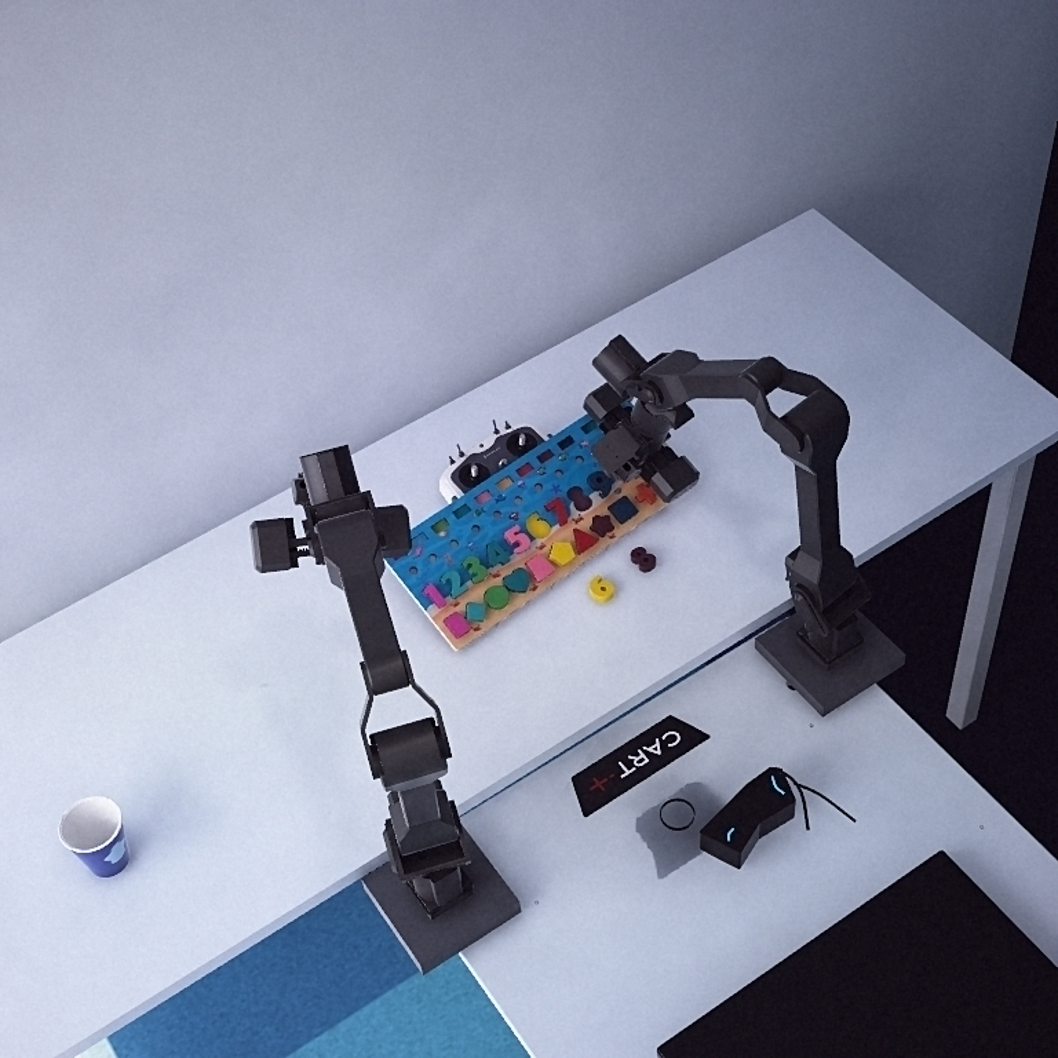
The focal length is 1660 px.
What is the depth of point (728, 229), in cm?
272.3
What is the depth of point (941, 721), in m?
3.000
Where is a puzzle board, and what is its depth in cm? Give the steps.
Location: (526, 475)
Endpoints: (488, 478), (559, 579)
Span in pixels = √((559 - 488)² + (579 - 478)²) = 123 px
Actual span ≈ 17.7 cm
Depth = focal length · actual span / span in pixels = 1660 · 17.7 / 123 = 238.9 cm
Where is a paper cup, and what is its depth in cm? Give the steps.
Location: (104, 839)
Endpoints: (71, 805), (127, 861)
Span in pixels = √((127 - 71)² + (861 - 805)²) = 79 px
Actual span ≈ 10.0 cm
Depth = focal length · actual span / span in pixels = 1660 · 10.0 / 79 = 210.1 cm
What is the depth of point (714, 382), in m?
2.014
